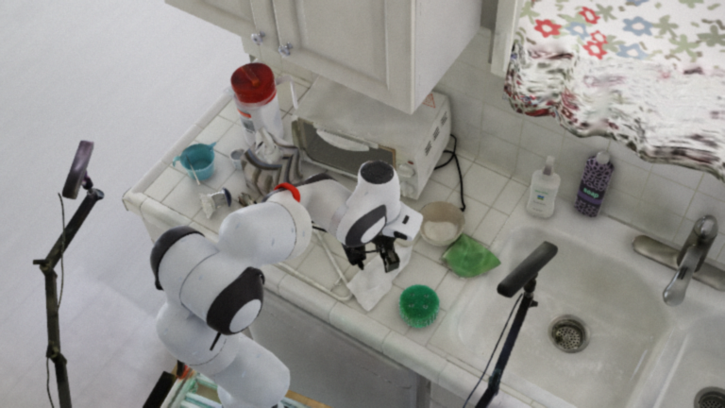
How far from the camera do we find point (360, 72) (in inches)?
73.32

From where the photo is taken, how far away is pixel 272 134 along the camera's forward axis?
2.297 meters

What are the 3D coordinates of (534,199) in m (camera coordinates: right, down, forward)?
(0.446, -0.011, 2.212)

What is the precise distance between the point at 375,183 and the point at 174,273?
0.467m

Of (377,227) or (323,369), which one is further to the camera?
(323,369)

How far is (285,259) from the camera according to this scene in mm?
1514

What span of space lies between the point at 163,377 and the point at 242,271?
78.6 centimetres

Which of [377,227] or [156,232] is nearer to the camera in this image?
[377,227]

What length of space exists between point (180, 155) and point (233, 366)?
2.863 feet

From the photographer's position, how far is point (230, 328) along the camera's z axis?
139.3 cm

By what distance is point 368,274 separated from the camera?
218.1 centimetres

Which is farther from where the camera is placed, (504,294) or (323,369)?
(323,369)

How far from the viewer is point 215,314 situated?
1.376 metres

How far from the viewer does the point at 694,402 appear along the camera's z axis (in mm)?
2155

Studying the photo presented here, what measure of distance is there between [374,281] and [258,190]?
426 millimetres

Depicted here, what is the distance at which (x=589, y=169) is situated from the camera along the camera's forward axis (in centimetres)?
211.5

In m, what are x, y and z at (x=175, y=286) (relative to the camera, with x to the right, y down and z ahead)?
(-0.310, 0.137, 1.415)
